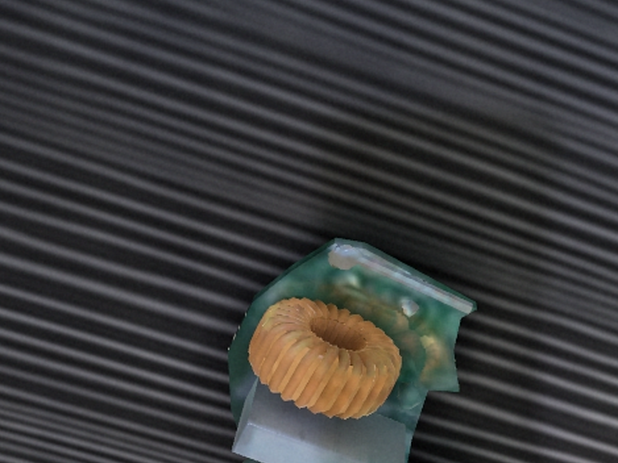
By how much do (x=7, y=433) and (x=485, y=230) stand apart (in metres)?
0.066

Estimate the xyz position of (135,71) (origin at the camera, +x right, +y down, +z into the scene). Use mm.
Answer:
(-18, -17, 104)

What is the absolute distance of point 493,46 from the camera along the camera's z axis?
0.323 feet

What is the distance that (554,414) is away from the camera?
0.118 m

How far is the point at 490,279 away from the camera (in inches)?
4.35

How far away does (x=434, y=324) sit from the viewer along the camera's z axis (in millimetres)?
110

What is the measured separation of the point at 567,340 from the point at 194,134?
5.1 centimetres

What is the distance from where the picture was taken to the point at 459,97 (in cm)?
10.1

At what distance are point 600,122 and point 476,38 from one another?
0.67 inches

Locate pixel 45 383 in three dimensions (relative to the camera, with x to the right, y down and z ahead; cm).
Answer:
(-3.2, 1.9, 12.3)

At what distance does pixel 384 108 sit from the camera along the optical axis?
0.103 m

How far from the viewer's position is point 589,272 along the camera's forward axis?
109 millimetres

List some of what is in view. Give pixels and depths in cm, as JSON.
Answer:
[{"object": "small green circuit board", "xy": [335, 374], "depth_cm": 10.0}]

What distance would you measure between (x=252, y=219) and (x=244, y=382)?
20mm

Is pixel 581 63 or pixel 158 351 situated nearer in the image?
pixel 581 63

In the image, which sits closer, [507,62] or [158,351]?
[507,62]

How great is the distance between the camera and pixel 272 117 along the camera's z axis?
0.105 metres
